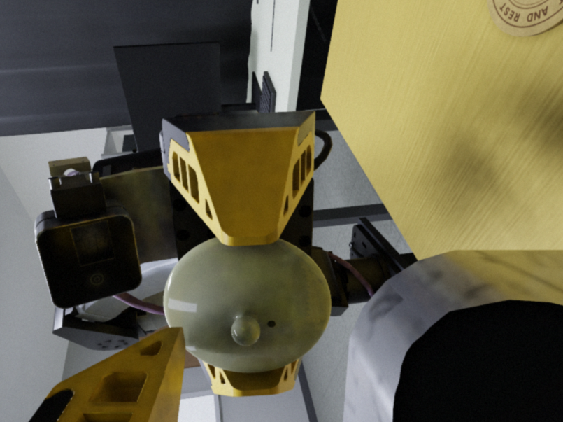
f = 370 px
Operator: left/right distance from the fingertips to the spot at (408,229)
Robot: Probably 191 mm to the right.
Operator: how much further does the gripper need to advance to be level with the spot at (422,63)
Robot: Something like 349 mm.
Operator: Identify whether the spot at (524,30) is left or right of the gripper in the image.
Robot: The answer is right.
Operator: How far past the fingertips, in the pointing direction, is the spot at (524,30)?
Robot: It's 232 mm.
Operator: Estimate how far the spot at (422,63) sits to the left or right of the gripper tips.
Robot: My estimate is 178 mm to the right.
Operator: Is the spot at (408,229) still farther away than 640 mm along the line the tool tip is pointing? Write 1 for yes and 0 for no.
Robot: 0
